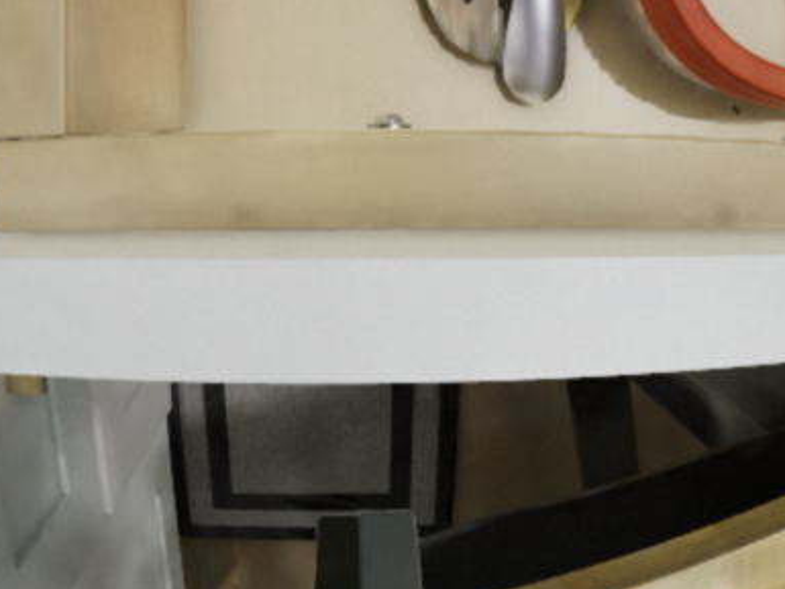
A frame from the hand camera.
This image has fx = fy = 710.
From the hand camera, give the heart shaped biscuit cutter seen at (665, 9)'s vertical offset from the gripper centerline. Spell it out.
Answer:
sixty-three millimetres up
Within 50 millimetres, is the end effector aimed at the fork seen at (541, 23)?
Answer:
no
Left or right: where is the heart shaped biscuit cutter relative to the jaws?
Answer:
right
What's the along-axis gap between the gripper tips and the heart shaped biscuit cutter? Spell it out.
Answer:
one hundred thirty-four millimetres
